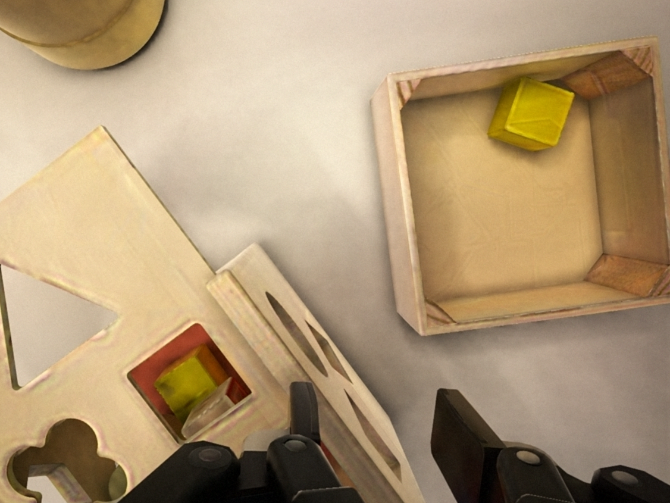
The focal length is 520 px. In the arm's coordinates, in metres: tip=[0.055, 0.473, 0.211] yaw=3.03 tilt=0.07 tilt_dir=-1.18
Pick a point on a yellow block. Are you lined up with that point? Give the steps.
Yellow block: at (535, 107)
Where the gripper would land: (333, 308)
Error right in the picture: about 0.097 m
Error up in the picture: about 0.125 m
Picture right, in the arm's axes = (cos(yaw), sin(yaw)) = (cos(3.03), sin(3.03)) = (-0.994, 0.111)
Picture up, in the arm's axes = (-sin(yaw), cos(yaw)) = (-0.111, -0.994)
Move = error right * picture right + error up * picture up = 0.097 * (-0.994, 0.111) + 0.125 * (-0.111, -0.994) = (-0.110, -0.113) m
Target = tip + move = (0.055, 0.473) + (-0.110, -0.113) = (-0.055, 0.360) m
Length of the move = sqrt((-0.110)^2 + (-0.113)^2) = 0.158 m
Lined up (within 0.02 m)? 0.158 >= 0.02, so no
